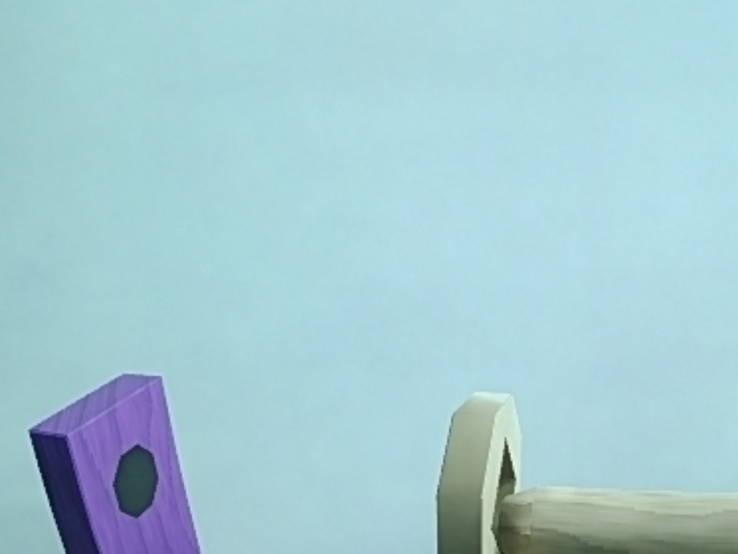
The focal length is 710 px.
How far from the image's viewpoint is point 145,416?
0.327 feet

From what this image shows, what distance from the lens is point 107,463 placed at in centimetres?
9.1

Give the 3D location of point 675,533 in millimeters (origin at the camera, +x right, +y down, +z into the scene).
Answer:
(32, 27, 67)

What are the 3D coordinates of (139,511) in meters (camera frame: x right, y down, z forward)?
(-0.034, 0.033, 0.097)

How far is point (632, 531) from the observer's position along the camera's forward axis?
0.07m

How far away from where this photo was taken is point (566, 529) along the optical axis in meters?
0.07

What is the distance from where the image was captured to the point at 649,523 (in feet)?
0.22

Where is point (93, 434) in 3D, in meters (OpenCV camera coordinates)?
(-0.037, 0.020, 0.089)

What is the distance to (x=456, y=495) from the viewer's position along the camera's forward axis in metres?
0.07

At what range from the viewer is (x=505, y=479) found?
8.7 cm

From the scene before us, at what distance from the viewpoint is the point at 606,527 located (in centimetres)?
7.0

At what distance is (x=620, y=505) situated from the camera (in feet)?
0.23
